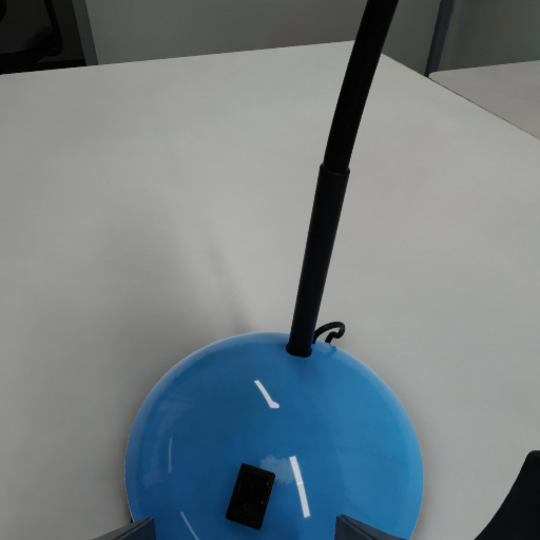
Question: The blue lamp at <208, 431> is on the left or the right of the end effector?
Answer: left

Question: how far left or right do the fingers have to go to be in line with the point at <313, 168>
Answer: right by 6.2 centimetres

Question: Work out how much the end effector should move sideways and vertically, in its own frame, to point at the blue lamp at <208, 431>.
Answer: left by 1.8 centimetres and down by 1.1 centimetres

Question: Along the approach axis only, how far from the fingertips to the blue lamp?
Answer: 5.7 centimetres

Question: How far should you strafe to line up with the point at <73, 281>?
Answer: left by 12.8 centimetres

